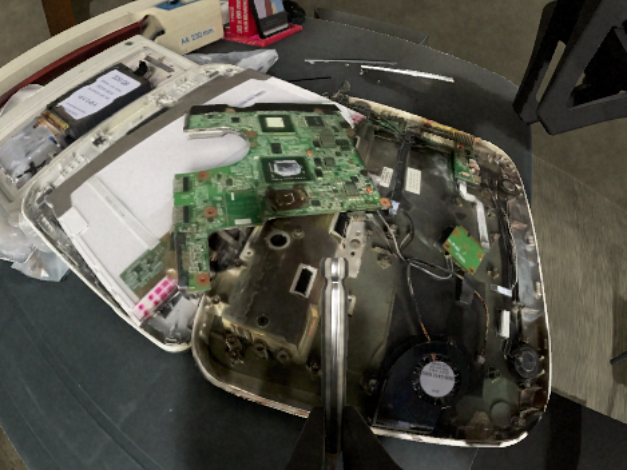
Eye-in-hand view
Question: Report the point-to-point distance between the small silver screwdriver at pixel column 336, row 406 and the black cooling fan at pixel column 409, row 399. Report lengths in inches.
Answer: about 3.4 inches

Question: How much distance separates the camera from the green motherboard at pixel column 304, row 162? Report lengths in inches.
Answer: about 8.7 inches

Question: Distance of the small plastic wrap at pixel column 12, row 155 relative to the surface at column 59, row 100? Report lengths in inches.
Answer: about 3.0 inches

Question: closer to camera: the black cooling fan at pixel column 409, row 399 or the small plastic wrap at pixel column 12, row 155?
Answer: the black cooling fan

